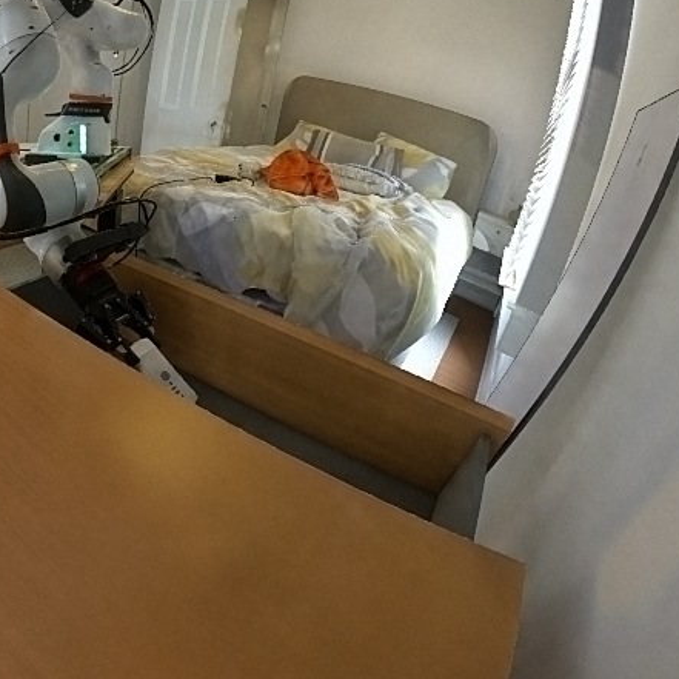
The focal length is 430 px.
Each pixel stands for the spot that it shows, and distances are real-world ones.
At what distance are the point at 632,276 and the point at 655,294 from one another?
123mm

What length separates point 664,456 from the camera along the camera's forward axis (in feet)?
0.978

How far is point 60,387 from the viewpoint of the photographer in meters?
0.318

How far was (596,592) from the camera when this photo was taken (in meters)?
0.291

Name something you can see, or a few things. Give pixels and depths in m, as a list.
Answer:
- tall rectangular board (630,177): 0.582 m
- orange cloth (301,171): 1.634 m

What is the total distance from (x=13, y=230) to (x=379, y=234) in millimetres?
887

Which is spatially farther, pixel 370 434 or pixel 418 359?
pixel 418 359

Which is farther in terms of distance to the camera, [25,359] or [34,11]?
[34,11]

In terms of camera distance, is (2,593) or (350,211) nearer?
(2,593)

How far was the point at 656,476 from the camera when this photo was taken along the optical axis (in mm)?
296

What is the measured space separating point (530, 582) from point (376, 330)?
0.704 m

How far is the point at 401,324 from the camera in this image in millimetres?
1062

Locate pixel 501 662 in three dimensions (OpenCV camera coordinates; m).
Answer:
(0.115, 0.209, 0.211)

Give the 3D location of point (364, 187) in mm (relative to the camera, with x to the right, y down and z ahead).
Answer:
(130, -728, 1952)

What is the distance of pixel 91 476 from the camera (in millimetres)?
255

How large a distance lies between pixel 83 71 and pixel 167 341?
0.715 metres

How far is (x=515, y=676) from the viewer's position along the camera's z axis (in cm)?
31.9

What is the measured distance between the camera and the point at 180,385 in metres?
0.608
